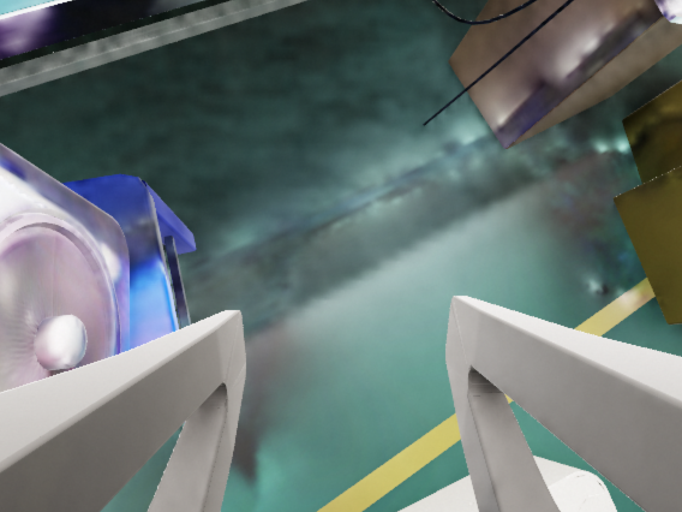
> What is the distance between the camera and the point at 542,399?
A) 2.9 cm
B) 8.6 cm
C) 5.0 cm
C) 5.0 cm
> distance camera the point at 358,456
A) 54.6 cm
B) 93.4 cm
B) 93.4 cm
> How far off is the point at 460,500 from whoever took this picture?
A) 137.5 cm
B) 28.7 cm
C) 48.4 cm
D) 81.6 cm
D) 81.6 cm
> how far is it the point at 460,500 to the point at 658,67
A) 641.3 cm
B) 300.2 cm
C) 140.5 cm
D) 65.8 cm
C) 140.5 cm
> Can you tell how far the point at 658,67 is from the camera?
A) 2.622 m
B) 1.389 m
B) 1.389 m
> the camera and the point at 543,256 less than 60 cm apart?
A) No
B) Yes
A) No
